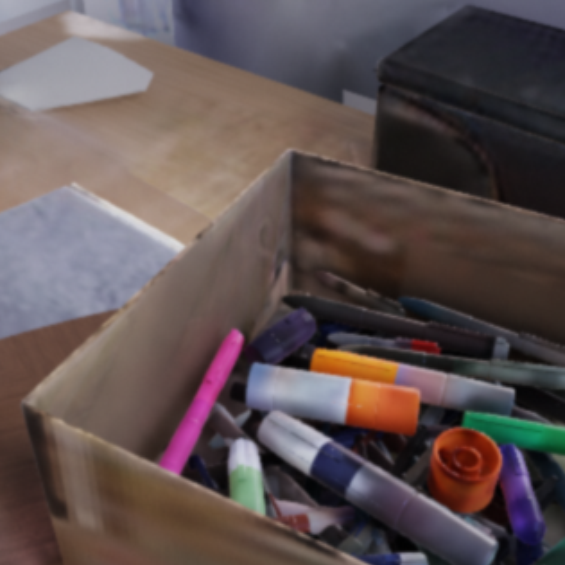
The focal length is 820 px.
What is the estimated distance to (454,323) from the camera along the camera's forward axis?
404mm

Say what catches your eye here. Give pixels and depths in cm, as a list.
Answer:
- orange cap (452, 465): 32.4 cm
- marker (320, 451): 32.6 cm
- glue stick (356, 400): 34.6 cm
- dark grey pen (420, 307): 41.0 cm

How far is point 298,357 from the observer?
1.295ft

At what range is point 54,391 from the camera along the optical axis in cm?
28.5

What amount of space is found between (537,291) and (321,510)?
14.5 cm

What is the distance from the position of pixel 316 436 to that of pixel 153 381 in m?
0.073

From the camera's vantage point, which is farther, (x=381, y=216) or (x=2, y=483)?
(x=381, y=216)

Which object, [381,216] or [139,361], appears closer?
[139,361]

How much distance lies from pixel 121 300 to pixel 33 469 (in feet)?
2.997

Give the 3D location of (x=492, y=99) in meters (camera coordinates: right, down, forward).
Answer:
(0.501, -0.439, 1.977)

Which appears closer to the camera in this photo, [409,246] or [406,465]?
[406,465]

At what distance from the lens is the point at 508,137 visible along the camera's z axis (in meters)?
2.003

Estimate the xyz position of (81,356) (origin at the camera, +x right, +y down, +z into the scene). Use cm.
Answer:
(-7.3, 2.7, 29.3)

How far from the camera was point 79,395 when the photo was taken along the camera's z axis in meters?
0.300

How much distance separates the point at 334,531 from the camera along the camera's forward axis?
0.325 meters

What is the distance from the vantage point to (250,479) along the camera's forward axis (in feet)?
1.048

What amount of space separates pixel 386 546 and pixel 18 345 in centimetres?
23.2

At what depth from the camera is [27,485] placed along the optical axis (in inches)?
14.72
